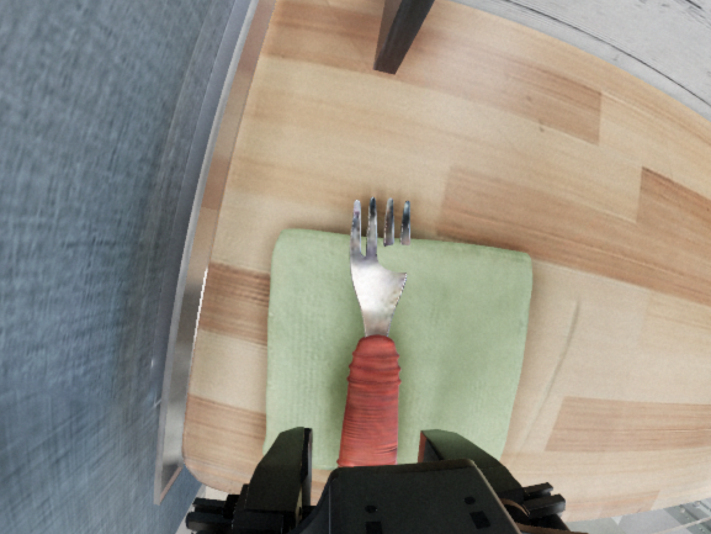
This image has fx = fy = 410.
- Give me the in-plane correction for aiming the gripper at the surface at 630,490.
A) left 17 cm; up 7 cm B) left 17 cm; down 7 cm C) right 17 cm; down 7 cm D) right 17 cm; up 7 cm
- C
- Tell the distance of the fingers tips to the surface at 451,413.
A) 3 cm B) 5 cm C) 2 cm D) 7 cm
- B
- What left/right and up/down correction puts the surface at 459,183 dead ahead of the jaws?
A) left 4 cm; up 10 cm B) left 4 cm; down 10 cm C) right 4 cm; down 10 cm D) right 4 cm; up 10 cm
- D
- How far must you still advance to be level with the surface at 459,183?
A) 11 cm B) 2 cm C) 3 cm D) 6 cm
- C
